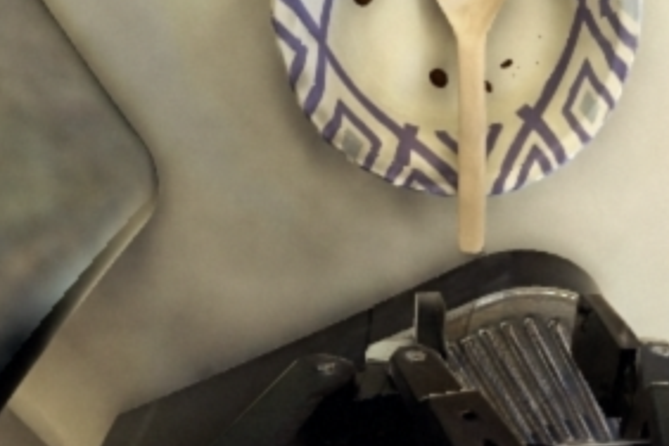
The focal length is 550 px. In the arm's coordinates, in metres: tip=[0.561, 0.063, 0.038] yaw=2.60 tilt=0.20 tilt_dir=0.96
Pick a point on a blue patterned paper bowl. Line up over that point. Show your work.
Blue patterned paper bowl: at (357, 110)
Spot straight below the gripper: (480, 219)
Offset right in the image ≈ -0.054 m
Offset up in the image ≈ 0.039 m
Image right, in the arm's axes = (cos(yaw), sin(yaw)) = (cos(2.60), sin(2.60)) = (-0.857, 0.516)
Image up, in the arm's axes = (-sin(yaw), cos(yaw)) = (-0.516, -0.857)
Move = offset right × image right + offset up × image up = -0.054 × (-0.857, 0.516) + 0.039 × (-0.516, -0.857) = (0.026, -0.061) m
New position = tip + move = (0.561, 0.063) + (0.026, -0.061) = (0.587, 0.002) m
Length of the move = √(0.026² + (-0.061)²) = 0.066 m
Lined up already (within 0.02 m)? 0.066 ≥ 0.02, so no
